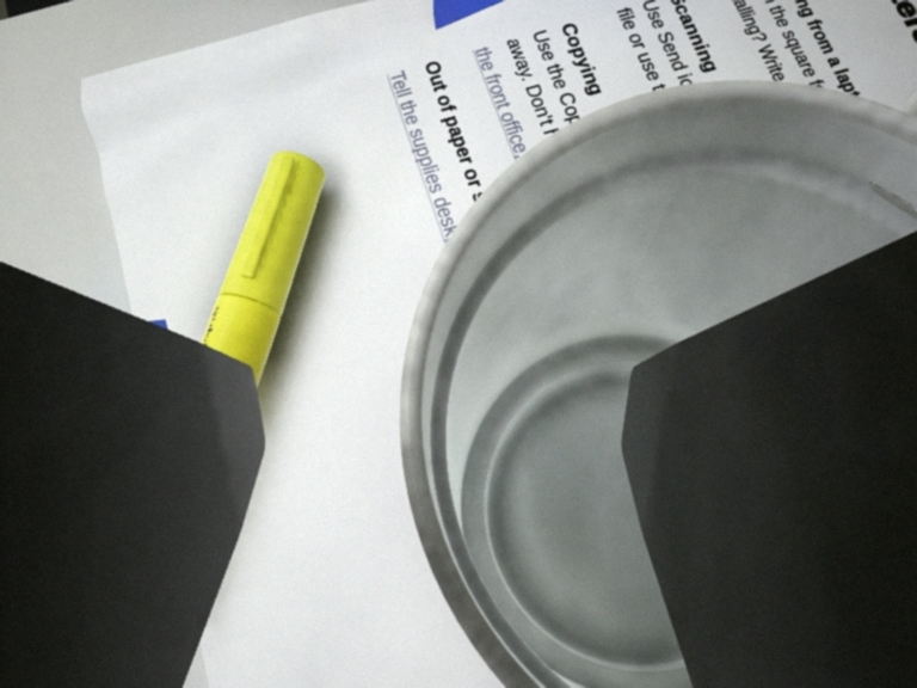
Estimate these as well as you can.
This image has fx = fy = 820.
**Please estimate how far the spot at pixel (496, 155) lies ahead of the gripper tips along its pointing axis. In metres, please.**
0.152 metres

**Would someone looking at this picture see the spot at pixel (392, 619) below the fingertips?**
yes

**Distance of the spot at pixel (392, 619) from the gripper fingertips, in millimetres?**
120 millimetres

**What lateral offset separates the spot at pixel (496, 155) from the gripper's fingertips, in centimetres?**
1.3 centimetres right

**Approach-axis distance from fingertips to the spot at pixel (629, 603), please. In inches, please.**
1.8 inches

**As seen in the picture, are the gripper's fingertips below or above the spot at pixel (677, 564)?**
above

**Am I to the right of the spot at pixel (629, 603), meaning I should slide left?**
no

